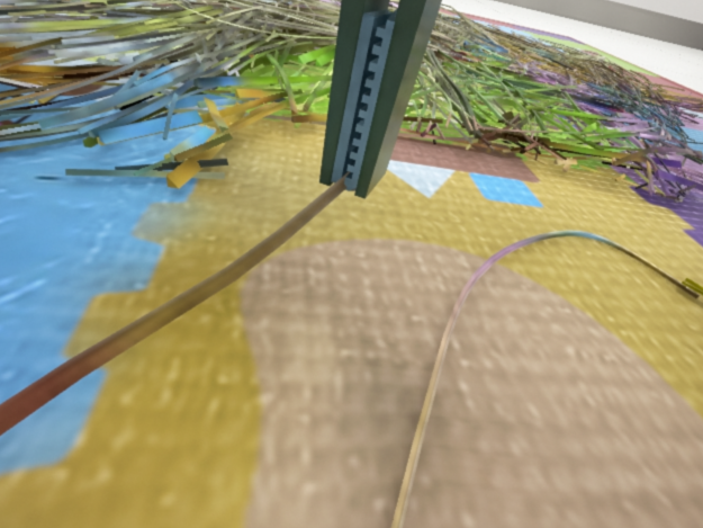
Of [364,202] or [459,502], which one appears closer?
[459,502]

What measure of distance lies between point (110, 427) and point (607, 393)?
0.15 metres

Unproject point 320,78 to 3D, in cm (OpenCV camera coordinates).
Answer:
(-2.3, -13.2, 32.4)

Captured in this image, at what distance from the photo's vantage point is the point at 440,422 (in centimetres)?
12.4

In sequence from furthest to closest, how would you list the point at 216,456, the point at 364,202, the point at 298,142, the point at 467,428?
1. the point at 298,142
2. the point at 364,202
3. the point at 467,428
4. the point at 216,456

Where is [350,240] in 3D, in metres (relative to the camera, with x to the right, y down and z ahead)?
(0.000, -0.010, 0.193)

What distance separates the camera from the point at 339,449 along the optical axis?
0.366 feet

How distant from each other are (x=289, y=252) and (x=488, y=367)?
0.281 ft

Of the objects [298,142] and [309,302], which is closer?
[309,302]

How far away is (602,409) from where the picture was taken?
0.14m

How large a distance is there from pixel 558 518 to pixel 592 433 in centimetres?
3.4

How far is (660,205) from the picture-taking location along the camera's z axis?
30.5 cm

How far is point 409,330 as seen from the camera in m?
0.15

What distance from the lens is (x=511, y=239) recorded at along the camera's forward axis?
22.3 cm

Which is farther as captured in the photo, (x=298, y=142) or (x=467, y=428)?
(x=298, y=142)

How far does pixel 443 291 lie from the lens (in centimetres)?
17.6

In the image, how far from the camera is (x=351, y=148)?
5.28 inches

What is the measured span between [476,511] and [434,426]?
2.4 cm

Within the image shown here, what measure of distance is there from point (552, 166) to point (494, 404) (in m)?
0.25

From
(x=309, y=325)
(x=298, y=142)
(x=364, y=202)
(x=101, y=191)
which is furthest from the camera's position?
(x=298, y=142)

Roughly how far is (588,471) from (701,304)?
0.446 ft

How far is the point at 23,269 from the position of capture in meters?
0.14

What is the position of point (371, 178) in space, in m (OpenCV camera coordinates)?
(0.006, -0.025, 0.132)
